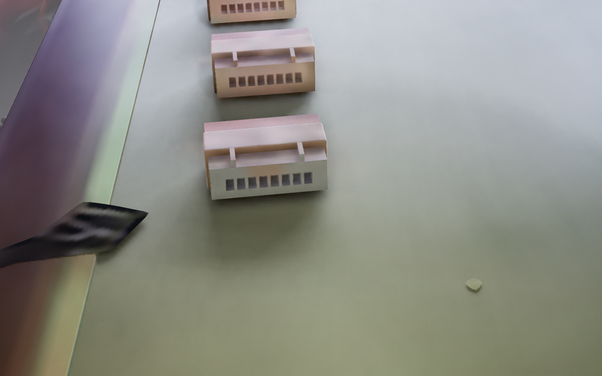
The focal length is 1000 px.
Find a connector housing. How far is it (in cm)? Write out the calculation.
Location: (278, 57)
Edges: (212, 66), (315, 59)
Size in pixels = sqrt((315 - 212)**2 + (66 - 59)**2) = 103 px
Physical size ~ 3.0 cm
Depth = focal length * physical size / size in pixels = 1000 * 3.0 / 103 = 29.1 cm
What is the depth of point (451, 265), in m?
0.229
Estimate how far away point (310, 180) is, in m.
0.252
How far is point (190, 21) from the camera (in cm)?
35.0
